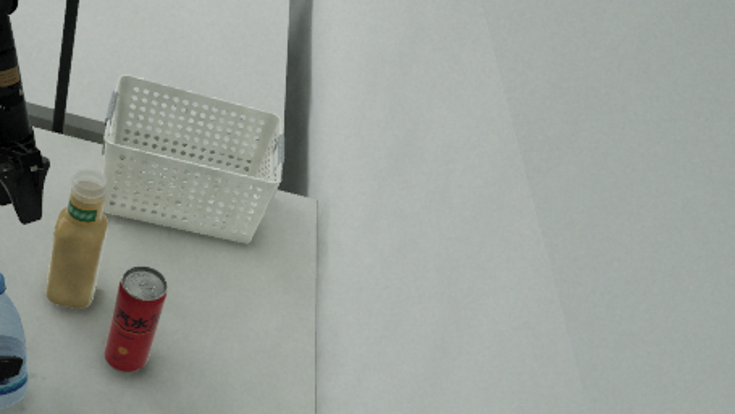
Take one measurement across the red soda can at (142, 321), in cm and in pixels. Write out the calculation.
True size ≈ 5.6 cm
Opposite edges: (113, 313), (158, 326)
Apparent size = sqrt((158 - 113)^2 + (326 - 313)^2) = 47 px
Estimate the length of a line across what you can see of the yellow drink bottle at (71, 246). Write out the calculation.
True size ≈ 6.2 cm
Opposite edges: (51, 243), (102, 253)
Apparent size = sqrt((102 - 51)^2 + (253 - 243)^2) = 52 px
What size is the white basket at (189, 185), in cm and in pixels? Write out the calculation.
True size ≈ 25.9 cm
Opposite edges: (103, 140), (281, 180)
Apparent size = sqrt((281 - 103)^2 + (180 - 140)^2) = 182 px
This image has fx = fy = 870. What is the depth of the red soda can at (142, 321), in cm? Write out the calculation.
Distance from the camera = focal length * true size / apparent size = 870 * 5.6 / 47 = 103.7 cm
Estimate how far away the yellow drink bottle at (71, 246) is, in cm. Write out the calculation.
Distance from the camera = focal length * true size / apparent size = 870 * 6.2 / 52 = 103.7 cm
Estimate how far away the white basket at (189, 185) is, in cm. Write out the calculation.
Distance from the camera = focal length * true size / apparent size = 870 * 25.9 / 182 = 123.8 cm
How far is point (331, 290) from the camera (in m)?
1.258
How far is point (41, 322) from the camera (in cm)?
113.1
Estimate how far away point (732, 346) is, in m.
0.429
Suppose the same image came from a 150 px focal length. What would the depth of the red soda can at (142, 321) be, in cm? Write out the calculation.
Distance from the camera = focal length * true size / apparent size = 150 * 5.6 / 47 = 17.9 cm
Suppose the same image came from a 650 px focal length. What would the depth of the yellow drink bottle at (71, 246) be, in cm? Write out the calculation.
Distance from the camera = focal length * true size / apparent size = 650 * 6.2 / 52 = 77.5 cm
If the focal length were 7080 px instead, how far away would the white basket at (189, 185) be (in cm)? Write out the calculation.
Distance from the camera = focal length * true size / apparent size = 7080 * 25.9 / 182 = 1007.5 cm
